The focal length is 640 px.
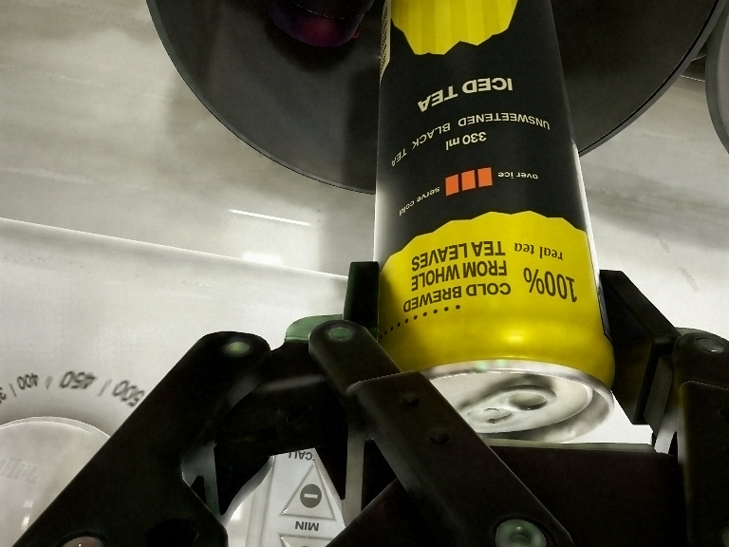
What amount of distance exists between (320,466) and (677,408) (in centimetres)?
6.3

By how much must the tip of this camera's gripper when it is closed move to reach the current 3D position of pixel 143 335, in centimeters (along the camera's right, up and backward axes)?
(-10.0, -1.4, -3.3)

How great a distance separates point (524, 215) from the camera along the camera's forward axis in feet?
0.465

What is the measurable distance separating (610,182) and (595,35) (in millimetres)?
109

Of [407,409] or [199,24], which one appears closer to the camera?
[407,409]

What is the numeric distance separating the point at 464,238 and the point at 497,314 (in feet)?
0.066

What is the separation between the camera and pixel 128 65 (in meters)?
0.292

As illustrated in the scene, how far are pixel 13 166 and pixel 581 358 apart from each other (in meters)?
0.240

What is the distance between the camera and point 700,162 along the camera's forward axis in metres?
0.340

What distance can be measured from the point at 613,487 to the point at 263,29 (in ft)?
0.739

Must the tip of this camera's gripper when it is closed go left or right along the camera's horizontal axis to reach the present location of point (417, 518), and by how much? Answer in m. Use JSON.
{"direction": "left", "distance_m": 0.023}

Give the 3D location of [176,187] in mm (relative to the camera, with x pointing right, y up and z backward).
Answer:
(-82, 37, -277)

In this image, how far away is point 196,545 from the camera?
0.073 metres

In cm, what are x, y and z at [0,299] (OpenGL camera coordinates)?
(-11.2, -0.8, -19.6)

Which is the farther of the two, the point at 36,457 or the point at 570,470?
the point at 36,457

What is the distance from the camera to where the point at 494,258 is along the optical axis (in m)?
0.136

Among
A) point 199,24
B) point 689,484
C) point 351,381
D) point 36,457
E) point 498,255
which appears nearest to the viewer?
point 689,484

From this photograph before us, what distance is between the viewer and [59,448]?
0.551 feet

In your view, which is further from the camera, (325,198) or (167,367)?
(325,198)

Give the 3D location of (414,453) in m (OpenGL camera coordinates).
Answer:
(0.006, -0.023, -0.083)

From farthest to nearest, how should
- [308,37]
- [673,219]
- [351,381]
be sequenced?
[673,219] → [308,37] → [351,381]

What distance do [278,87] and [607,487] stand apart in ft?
0.673

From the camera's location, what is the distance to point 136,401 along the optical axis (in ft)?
0.646

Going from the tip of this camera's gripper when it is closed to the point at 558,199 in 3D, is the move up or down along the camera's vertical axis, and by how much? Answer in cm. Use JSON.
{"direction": "up", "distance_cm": 2.3}

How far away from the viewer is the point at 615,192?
13.25 inches

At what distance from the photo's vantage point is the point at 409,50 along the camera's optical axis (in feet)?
0.597

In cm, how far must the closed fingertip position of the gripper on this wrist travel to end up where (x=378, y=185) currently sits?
4.0
